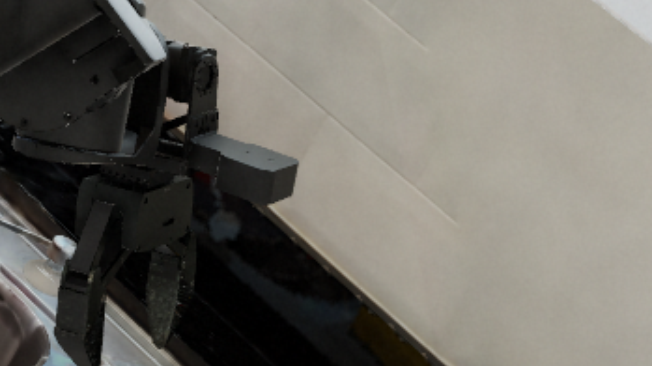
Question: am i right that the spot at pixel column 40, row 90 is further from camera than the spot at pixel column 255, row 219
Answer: No.

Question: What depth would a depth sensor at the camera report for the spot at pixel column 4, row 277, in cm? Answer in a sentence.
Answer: By my estimate, the spot at pixel column 4, row 277 is 205 centimetres from the camera.

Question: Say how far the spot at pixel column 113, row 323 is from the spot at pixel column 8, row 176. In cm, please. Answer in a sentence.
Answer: The Euclidean distance from the spot at pixel column 113, row 323 to the spot at pixel column 8, row 176 measures 17 centimetres.

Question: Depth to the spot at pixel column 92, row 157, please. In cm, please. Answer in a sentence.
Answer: The distance between the lens and the spot at pixel column 92, row 157 is 173 centimetres.

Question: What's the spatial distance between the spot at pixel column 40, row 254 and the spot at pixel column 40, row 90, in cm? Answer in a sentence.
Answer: Measured point to point, the spot at pixel column 40, row 254 and the spot at pixel column 40, row 90 are 55 centimetres apart.

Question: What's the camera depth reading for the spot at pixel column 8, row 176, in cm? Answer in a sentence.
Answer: The picture puts the spot at pixel column 8, row 176 at a depth of 214 centimetres.

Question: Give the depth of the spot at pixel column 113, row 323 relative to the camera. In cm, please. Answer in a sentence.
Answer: The distance from the camera to the spot at pixel column 113, row 323 comes out to 206 centimetres.

